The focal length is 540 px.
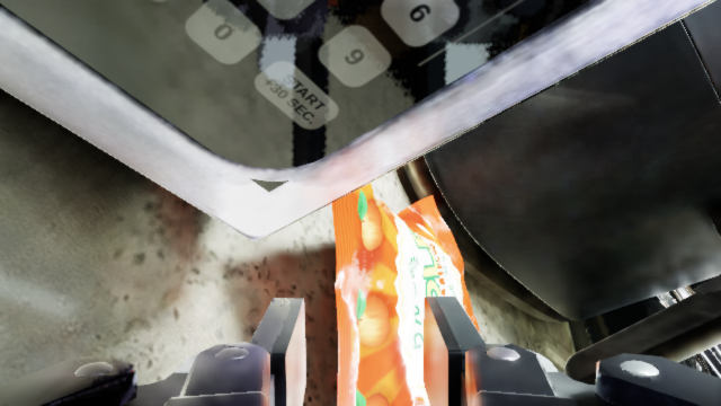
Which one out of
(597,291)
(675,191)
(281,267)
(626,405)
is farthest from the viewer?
(597,291)

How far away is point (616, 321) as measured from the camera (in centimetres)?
43.7

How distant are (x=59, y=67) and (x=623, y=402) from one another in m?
0.11

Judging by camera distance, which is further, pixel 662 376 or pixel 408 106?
pixel 408 106

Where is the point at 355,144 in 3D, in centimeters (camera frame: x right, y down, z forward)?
(-0.1, -1.3, 11.7)

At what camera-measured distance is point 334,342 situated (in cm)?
20.6

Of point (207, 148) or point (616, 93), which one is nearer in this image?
point (207, 148)

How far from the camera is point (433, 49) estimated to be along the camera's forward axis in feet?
0.32

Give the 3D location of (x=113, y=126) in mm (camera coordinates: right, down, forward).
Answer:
(-55, -17, 119)

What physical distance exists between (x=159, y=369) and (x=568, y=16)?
0.424 feet

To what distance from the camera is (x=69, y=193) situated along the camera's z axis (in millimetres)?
144

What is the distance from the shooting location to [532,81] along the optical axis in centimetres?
10.9

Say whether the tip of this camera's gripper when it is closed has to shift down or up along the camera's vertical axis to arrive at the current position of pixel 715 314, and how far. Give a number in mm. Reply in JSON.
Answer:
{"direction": "down", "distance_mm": 21}

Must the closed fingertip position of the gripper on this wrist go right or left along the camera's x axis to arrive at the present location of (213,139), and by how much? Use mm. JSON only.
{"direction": "left", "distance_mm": 33}

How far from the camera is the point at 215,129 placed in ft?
0.38

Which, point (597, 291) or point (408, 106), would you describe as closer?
point (408, 106)

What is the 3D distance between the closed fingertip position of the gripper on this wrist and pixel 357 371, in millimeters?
47

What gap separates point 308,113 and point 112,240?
2.95 inches

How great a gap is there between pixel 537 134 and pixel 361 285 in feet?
0.47

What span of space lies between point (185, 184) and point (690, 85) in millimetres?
221

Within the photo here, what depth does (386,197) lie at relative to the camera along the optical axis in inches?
11.31

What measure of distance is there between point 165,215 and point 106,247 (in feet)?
0.08

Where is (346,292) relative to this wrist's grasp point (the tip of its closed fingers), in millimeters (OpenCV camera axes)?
(-6, -5, 36)

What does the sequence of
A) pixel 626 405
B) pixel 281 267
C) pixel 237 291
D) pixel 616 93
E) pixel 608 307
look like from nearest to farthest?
pixel 626 405 < pixel 237 291 < pixel 281 267 < pixel 616 93 < pixel 608 307

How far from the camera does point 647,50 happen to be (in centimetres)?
24.1

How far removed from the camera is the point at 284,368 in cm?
9.1

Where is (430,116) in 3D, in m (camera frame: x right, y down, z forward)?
(0.015, -0.018, 0.113)
